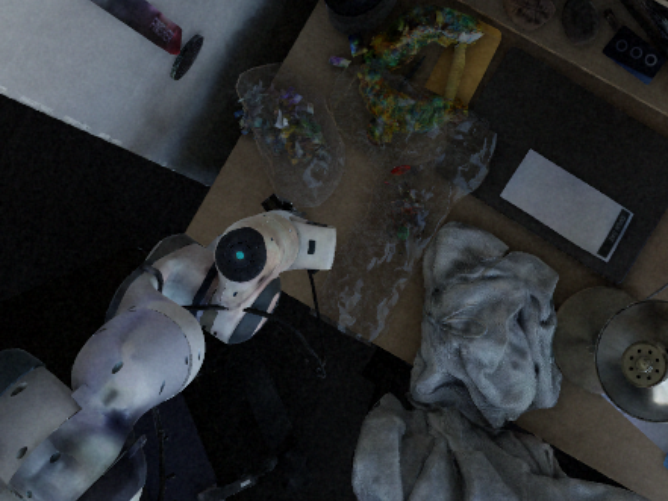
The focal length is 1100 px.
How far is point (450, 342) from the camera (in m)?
1.701
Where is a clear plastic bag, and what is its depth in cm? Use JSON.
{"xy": [399, 245], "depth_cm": 178.1}
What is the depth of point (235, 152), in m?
1.830
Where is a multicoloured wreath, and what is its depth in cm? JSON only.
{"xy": [385, 102], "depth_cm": 174.9}
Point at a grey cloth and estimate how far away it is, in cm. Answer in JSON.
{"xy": [467, 323], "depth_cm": 170.3}
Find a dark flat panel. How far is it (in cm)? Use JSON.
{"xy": [573, 129], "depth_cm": 181.0}
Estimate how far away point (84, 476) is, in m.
1.110
